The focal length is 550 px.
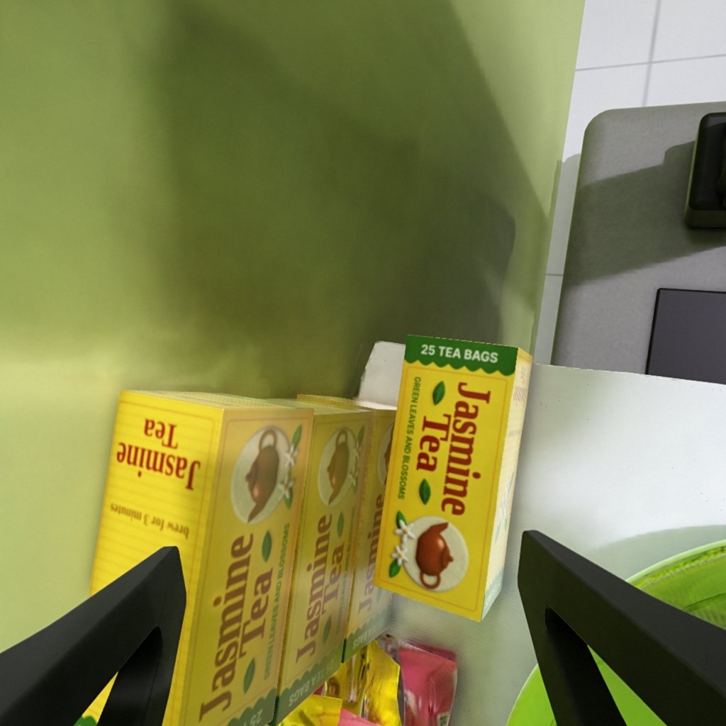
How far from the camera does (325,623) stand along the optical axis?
272mm

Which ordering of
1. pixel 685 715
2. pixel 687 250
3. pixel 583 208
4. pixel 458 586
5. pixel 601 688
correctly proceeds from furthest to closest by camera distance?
pixel 583 208 > pixel 687 250 > pixel 458 586 > pixel 601 688 > pixel 685 715

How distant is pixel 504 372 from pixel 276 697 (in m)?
0.184

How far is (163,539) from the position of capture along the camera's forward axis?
0.644 ft

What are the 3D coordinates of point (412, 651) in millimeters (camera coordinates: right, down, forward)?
(30, 172, 326)

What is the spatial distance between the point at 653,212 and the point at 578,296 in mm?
158

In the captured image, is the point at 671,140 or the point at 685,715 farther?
the point at 671,140

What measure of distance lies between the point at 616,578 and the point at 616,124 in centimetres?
92.1

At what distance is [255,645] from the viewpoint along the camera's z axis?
0.222 metres

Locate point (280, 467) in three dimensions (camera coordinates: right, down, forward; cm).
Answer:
(-3.4, 4.3, 22.3)

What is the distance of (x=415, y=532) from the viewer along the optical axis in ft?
0.947

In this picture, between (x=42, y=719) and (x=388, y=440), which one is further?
(x=388, y=440)

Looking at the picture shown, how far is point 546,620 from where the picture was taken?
9.8cm

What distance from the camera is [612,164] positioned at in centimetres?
83.5

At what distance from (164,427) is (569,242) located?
32.05 inches

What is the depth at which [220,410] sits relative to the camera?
0.622 feet

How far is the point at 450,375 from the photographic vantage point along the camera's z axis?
286 millimetres
